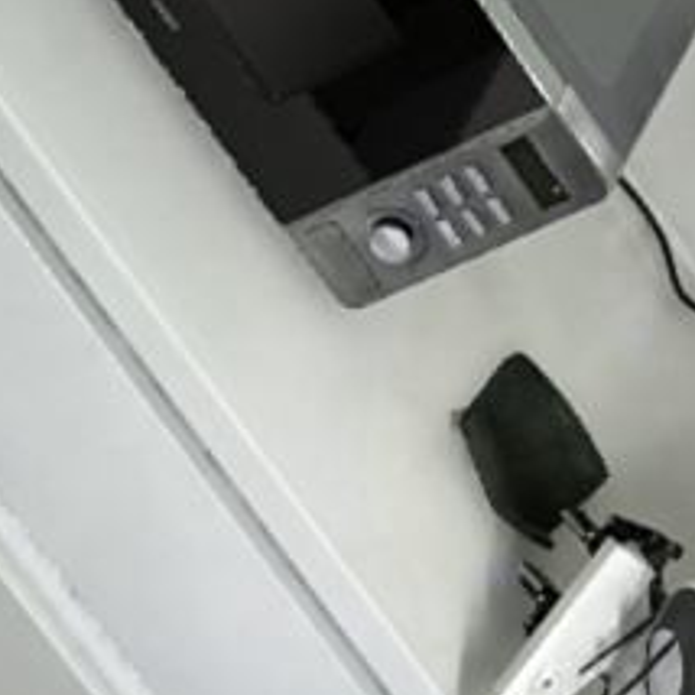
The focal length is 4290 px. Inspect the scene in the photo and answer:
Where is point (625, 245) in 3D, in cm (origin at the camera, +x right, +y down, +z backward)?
(21.6, -7.9, -333.8)

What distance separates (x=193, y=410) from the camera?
2.900m

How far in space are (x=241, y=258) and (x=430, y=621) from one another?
0.935ft

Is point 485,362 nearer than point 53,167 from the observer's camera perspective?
No

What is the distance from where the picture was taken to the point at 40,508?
3005 mm

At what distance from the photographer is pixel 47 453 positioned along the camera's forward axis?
2974mm

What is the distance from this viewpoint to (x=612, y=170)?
286.7 cm

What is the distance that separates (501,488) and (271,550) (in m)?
0.205

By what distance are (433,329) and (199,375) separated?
27.6 cm

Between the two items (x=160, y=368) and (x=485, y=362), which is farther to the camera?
(x=485, y=362)

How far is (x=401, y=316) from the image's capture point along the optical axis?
3.076m

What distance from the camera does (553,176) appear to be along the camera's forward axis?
2874mm

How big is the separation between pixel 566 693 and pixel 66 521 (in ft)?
1.245

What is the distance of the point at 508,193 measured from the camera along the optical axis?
113.94 inches

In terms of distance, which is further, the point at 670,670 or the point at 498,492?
the point at 498,492

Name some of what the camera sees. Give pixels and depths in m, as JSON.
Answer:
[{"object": "silver microwave", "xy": [443, 30], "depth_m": 2.835}]

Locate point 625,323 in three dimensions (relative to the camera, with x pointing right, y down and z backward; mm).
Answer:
(214, -19, -3301)

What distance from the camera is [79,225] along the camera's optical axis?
2.846 metres
